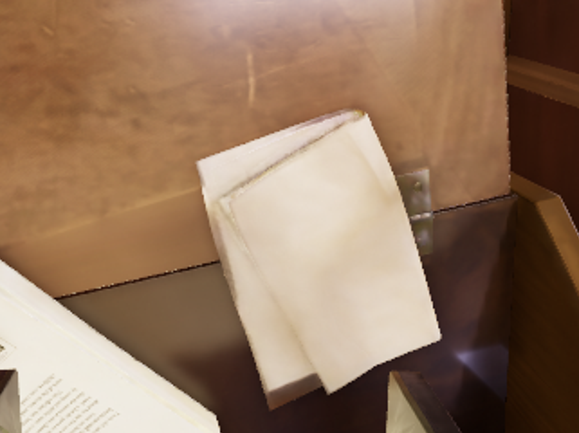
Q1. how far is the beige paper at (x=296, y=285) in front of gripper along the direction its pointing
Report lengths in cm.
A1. around 25.5 centimeters

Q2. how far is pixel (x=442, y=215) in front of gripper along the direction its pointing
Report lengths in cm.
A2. around 27.6 centimeters

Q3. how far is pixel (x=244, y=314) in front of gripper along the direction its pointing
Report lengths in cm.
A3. around 25.2 centimeters

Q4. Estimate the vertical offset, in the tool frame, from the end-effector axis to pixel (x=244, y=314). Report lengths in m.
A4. 0.081 meters down

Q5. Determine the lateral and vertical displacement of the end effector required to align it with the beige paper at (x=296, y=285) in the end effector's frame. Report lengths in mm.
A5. 56 millimeters to the right, 63 millimeters down

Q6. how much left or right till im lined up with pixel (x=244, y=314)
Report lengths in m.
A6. 0.024 meters to the right

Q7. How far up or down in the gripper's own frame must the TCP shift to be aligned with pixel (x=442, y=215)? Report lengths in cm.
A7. 2.3 centimeters down

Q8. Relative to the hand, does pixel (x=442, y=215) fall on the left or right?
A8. right

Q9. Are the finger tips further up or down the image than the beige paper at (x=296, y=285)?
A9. down

